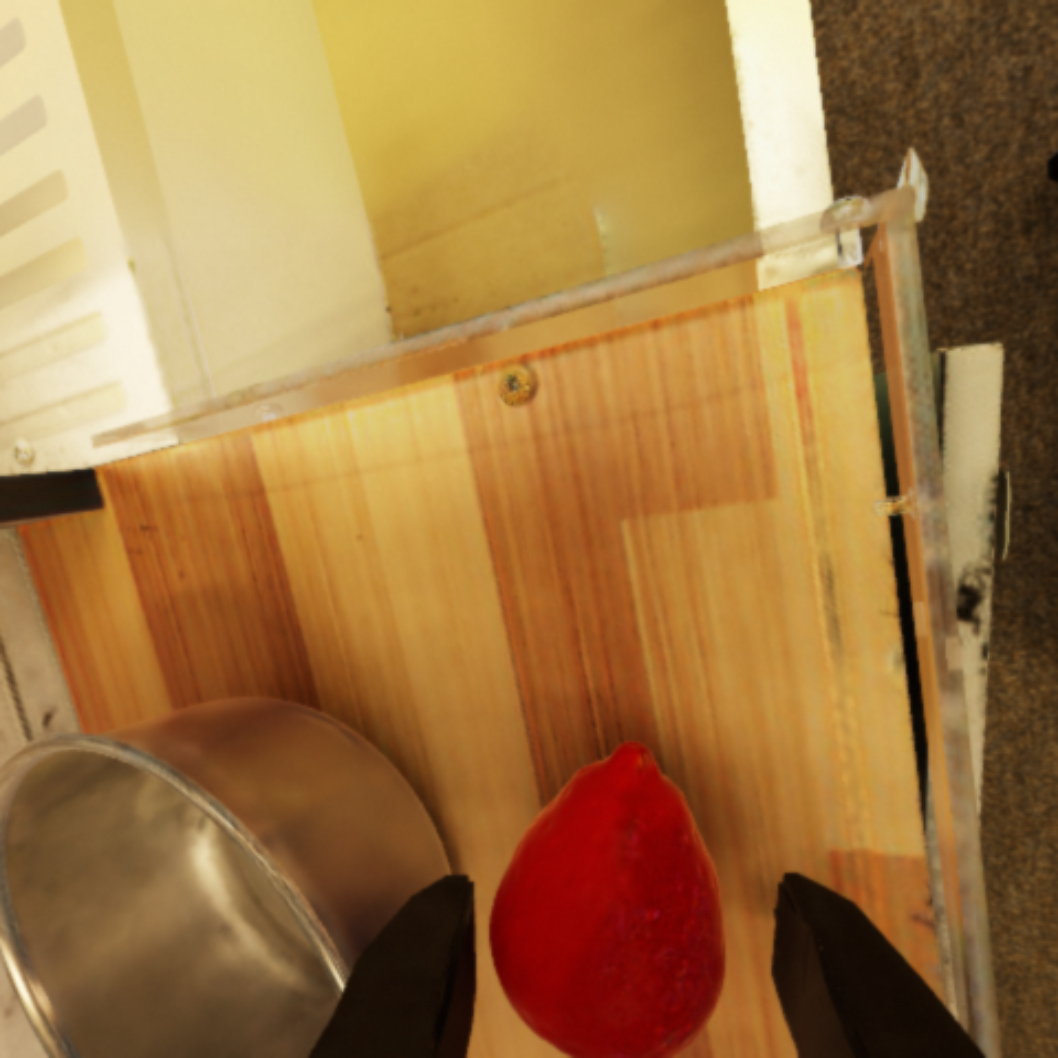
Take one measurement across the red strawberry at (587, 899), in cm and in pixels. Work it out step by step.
Actual size: about 3.9 cm
Edges: (493, 899), (720, 899)
Size in pixels = 720 - 493 = 227 px
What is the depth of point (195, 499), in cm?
15.5
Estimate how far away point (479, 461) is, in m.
0.123
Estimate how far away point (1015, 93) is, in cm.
47.8
